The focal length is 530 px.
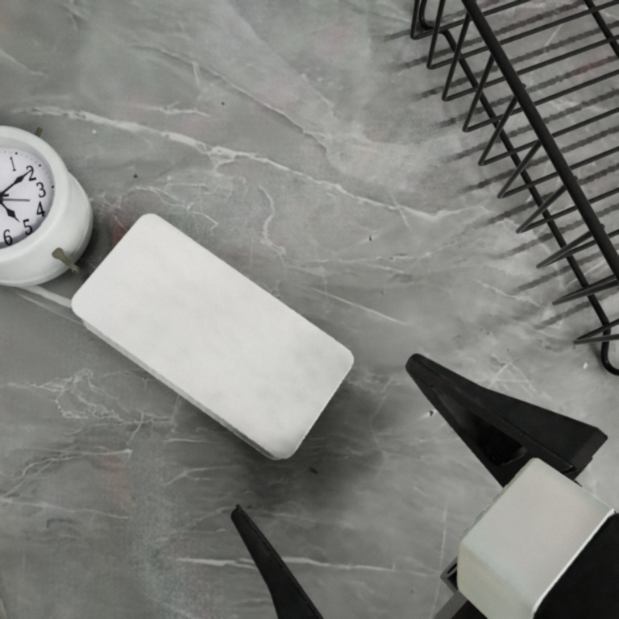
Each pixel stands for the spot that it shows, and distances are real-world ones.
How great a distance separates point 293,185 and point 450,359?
15.3cm

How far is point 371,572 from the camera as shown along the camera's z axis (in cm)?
30.8

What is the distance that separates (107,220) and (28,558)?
0.659 feet

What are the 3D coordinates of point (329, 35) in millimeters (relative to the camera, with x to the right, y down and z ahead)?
(14, -197, 384)

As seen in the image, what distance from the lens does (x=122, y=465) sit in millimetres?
308

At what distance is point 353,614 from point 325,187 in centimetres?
26.1

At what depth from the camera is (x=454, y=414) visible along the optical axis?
24.0 cm

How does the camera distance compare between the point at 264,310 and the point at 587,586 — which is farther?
the point at 264,310

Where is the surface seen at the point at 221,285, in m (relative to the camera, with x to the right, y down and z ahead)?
(-0.047, -0.013, 0.281)

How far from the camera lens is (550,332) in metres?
0.350

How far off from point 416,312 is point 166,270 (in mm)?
159

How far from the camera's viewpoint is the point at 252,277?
0.339m

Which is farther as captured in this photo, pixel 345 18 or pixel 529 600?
pixel 345 18

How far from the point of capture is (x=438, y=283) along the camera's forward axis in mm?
350

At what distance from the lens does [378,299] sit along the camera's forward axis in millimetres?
344

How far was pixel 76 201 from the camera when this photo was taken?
308 mm

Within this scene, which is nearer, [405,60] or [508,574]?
[508,574]
